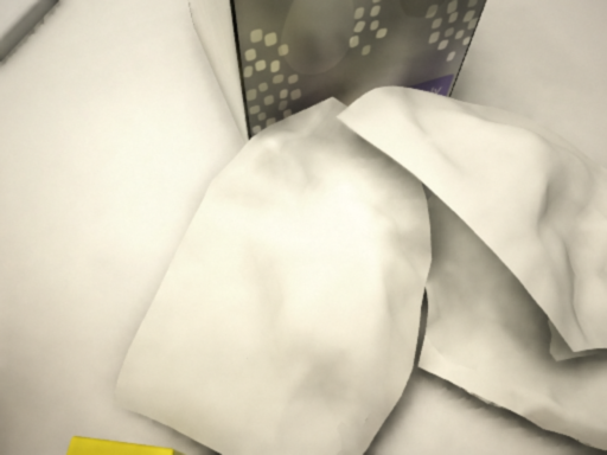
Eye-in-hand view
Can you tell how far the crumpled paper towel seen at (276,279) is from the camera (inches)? 7.7
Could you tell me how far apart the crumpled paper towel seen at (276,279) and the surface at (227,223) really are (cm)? 3.7
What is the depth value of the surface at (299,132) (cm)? 21.6
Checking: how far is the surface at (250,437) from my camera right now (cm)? 17.2
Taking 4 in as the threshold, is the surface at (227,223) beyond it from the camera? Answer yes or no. yes
